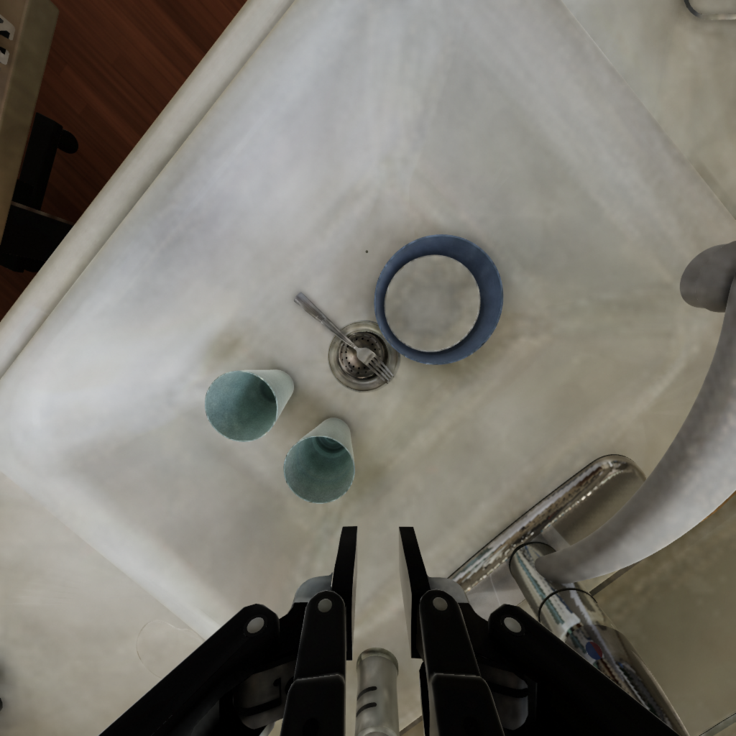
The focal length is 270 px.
Query: i need the depth for the surface at (732, 88)
Answer in mm. Digits only.
Result: 208
Query: Tell me the distance from the viewpoint to the small bowl @ (421, 313). Answer in mm. Digits only.
Result: 415
Query: Is the teal cup @ (232, 395) or is the faucet spout @ (658, 523) the farther one from the camera?
Result: teal cup
